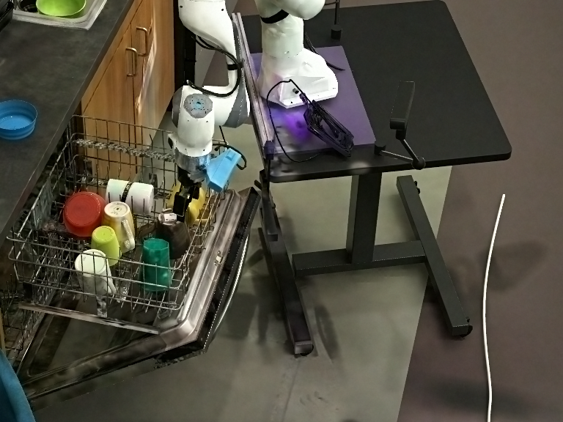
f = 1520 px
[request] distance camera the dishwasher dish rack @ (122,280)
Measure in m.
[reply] 3.82 m
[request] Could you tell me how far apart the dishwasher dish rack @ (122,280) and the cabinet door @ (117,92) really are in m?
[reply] 0.83 m
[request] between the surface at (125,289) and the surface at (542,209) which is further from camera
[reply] the surface at (542,209)
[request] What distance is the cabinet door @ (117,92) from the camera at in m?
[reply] 4.46 m
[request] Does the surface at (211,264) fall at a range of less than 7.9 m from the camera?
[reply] yes
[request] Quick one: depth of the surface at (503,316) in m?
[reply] 4.63 m
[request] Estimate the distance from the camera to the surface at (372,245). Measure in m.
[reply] 4.63 m
